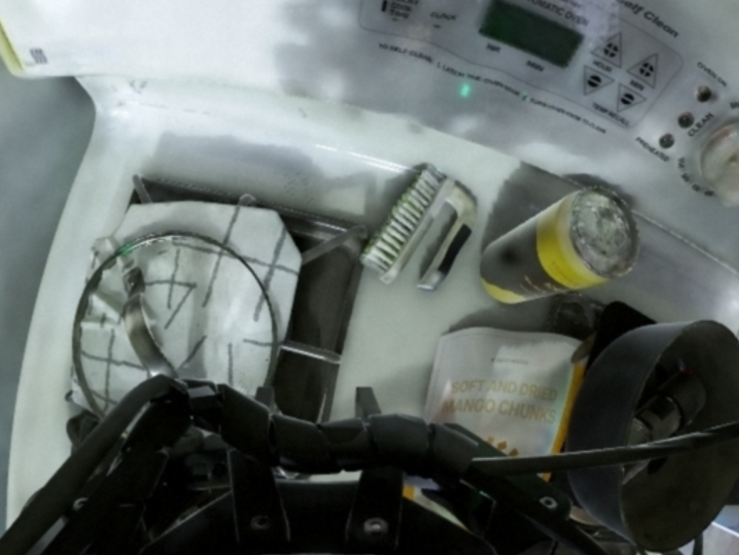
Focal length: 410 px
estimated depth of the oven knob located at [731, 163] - 15.4 cm
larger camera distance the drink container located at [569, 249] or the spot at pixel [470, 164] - the spot at pixel [470, 164]
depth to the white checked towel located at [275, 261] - 28.8 cm
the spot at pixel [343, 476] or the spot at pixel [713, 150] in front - the spot at pixel [713, 150]
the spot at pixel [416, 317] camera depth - 34.2 cm
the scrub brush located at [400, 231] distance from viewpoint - 31.7 cm
